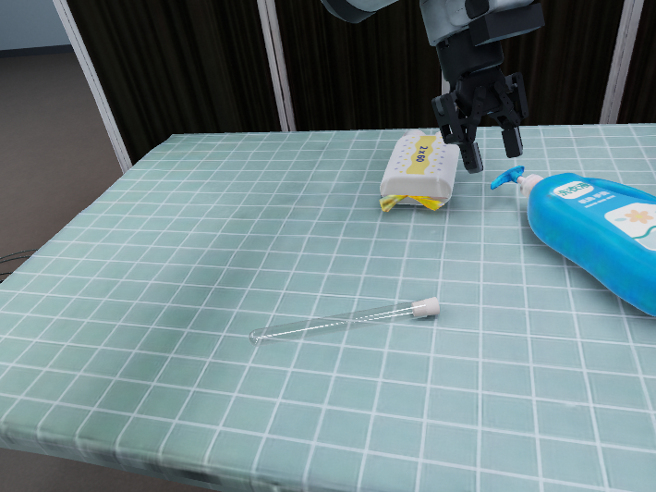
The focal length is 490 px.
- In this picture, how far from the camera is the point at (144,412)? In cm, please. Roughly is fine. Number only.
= 49
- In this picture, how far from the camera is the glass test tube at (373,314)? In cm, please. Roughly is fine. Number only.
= 53
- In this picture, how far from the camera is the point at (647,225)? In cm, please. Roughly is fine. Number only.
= 50
